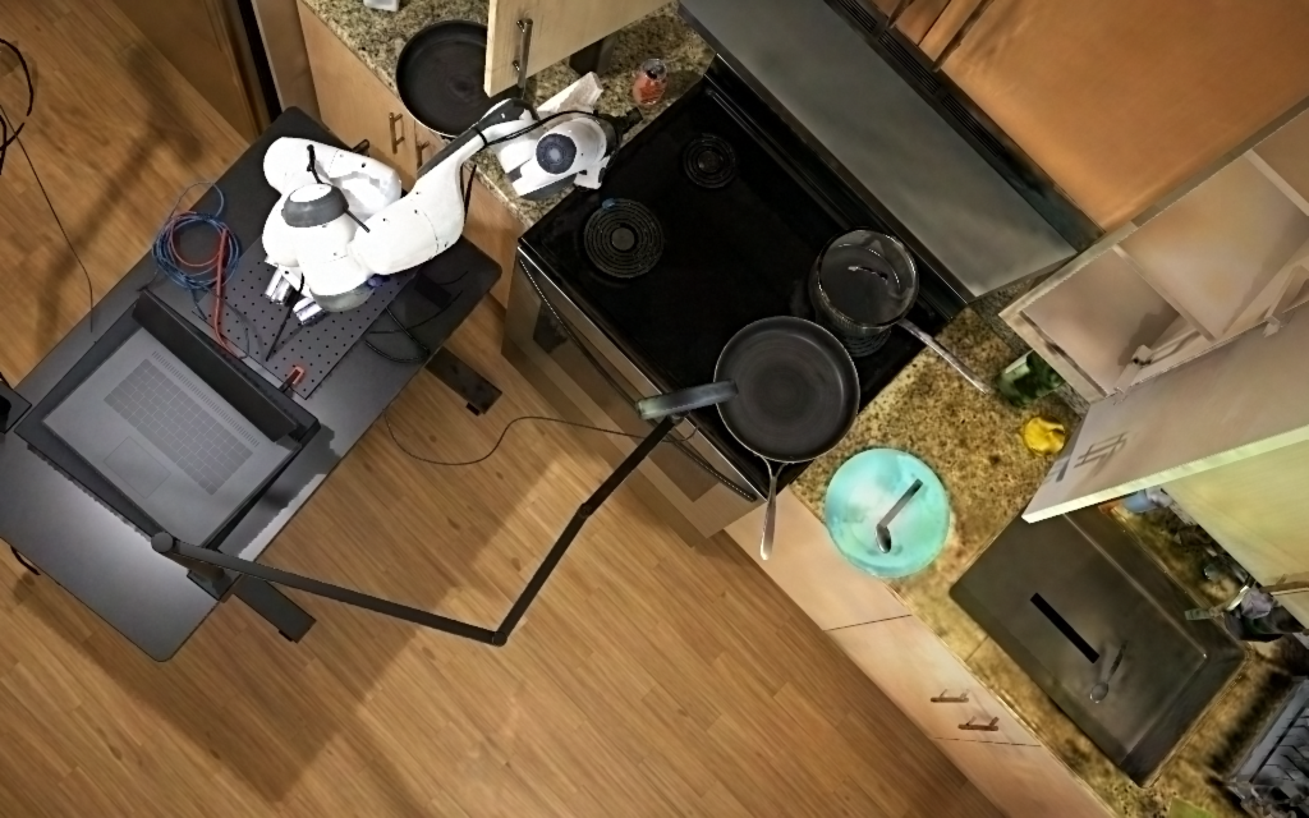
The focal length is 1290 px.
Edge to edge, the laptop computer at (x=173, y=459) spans 0.40m.
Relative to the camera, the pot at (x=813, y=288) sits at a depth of 2.71m.
